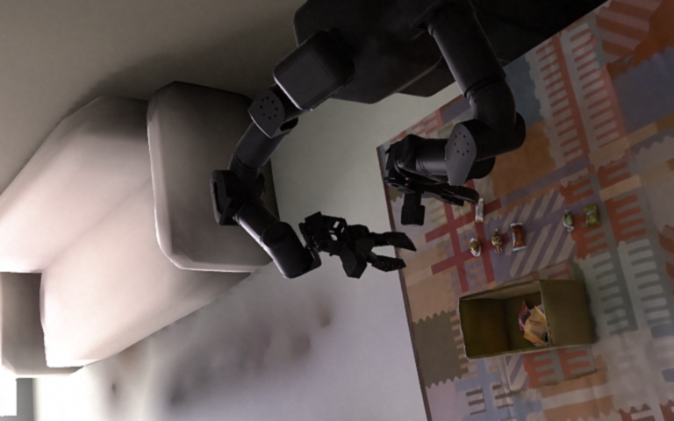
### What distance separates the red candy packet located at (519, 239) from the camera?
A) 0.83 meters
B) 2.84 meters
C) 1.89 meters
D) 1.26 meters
C

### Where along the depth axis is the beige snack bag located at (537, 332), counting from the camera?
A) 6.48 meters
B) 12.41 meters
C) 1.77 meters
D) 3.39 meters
C

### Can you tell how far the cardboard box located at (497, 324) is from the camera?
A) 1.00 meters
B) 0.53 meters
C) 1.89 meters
C

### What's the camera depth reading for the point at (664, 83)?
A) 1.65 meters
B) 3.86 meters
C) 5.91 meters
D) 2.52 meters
A

